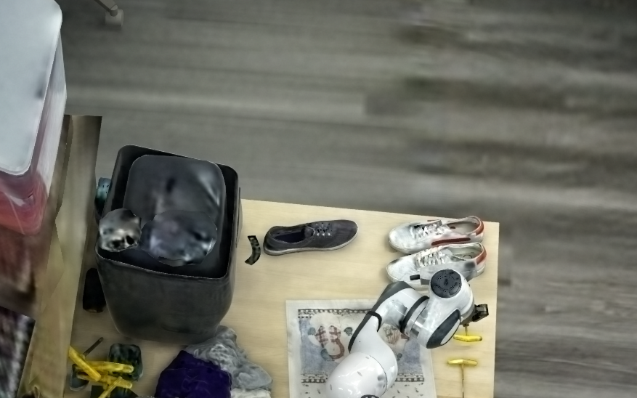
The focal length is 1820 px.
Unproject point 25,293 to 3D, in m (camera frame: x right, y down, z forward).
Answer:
(-0.649, 0.210, 4.027)

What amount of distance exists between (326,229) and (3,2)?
0.97 m

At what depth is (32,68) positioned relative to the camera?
3.98 m

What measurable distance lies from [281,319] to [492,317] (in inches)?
20.18

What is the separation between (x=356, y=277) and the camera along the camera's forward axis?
4.46 meters

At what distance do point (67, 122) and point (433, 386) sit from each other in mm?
1062

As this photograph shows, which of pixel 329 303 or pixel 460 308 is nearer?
pixel 460 308

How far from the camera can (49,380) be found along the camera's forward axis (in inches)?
154.23

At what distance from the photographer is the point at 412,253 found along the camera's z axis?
4493 mm

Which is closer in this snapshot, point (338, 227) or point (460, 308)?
point (460, 308)

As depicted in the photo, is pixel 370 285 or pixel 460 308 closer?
pixel 460 308

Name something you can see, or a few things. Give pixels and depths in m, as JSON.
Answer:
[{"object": "dark grey shoe", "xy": [280, 244], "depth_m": 4.433}, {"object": "grey crumpled cloth", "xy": [253, 378], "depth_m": 4.243}]

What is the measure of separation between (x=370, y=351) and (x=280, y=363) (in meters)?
0.50

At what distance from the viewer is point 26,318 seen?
13.091 ft

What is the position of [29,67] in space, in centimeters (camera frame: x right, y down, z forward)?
(-63.1, -28.6, 398.0)

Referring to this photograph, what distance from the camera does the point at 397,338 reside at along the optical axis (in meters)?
4.37

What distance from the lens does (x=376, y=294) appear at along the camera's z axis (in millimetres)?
4436

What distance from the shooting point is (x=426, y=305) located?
403.9cm
